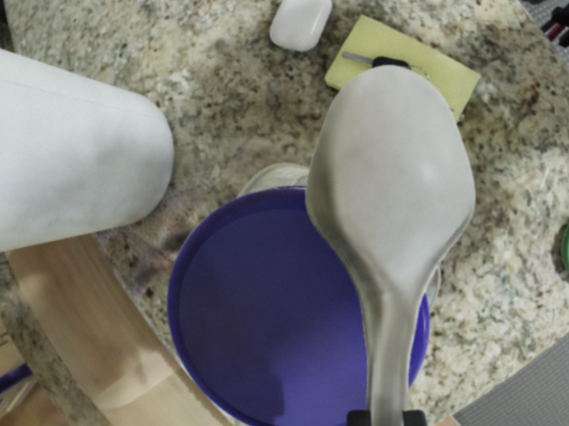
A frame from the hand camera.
The point at x=243, y=266 — depth?
=> About 0.141 meters
From the camera, how far is the small white container at pixel x=298, y=23?
=> About 0.280 meters
The white spoon at pixel x=392, y=215 is how far from the small white container at pixel x=298, y=23?
=> About 0.267 meters
